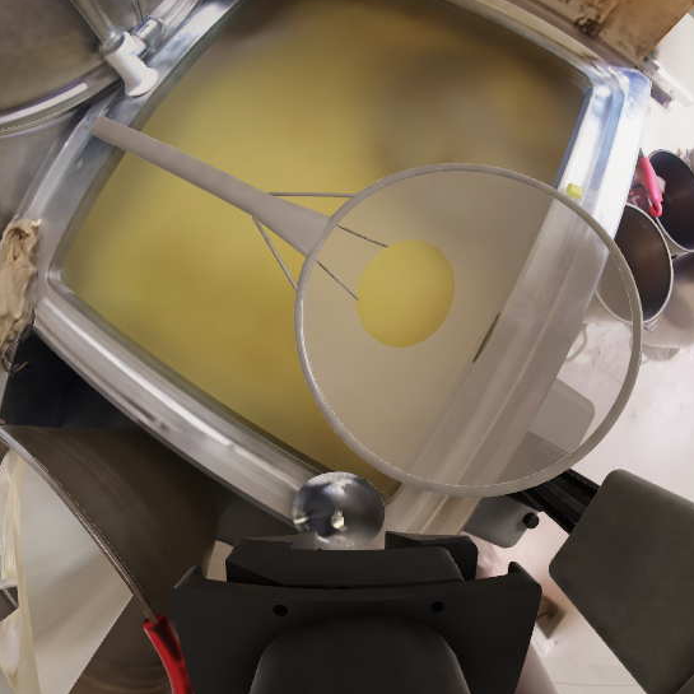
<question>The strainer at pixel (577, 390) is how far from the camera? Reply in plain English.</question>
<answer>The depth of the strainer at pixel (577, 390) is 9.1 in.</answer>
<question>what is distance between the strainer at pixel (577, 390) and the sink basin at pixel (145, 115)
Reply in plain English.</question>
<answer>The straight-line distance between the strainer at pixel (577, 390) and the sink basin at pixel (145, 115) is 18.6 in.</answer>
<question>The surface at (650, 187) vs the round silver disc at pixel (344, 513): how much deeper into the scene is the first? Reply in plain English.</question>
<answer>The depth of the surface at (650, 187) minus the depth of the round silver disc at pixel (344, 513) comes out to 7.3 in.</answer>
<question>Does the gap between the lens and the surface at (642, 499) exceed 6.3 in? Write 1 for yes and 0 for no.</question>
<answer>1</answer>
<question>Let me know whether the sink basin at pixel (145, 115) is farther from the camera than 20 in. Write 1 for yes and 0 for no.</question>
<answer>0</answer>
